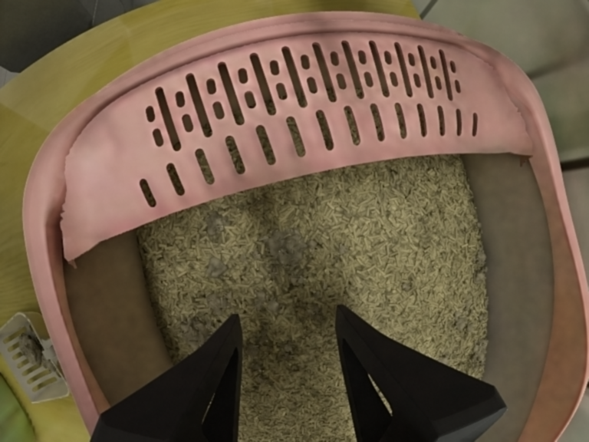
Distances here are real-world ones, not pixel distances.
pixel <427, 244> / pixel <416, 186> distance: 4.9cm
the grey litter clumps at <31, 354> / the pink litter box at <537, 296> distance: 48.6cm
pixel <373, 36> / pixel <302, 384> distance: 24.4cm
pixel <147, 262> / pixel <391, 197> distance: 18.9cm
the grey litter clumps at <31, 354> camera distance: 15.9cm
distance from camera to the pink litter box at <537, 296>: 14.3cm
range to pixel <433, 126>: 11.8cm
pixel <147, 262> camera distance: 17.3cm
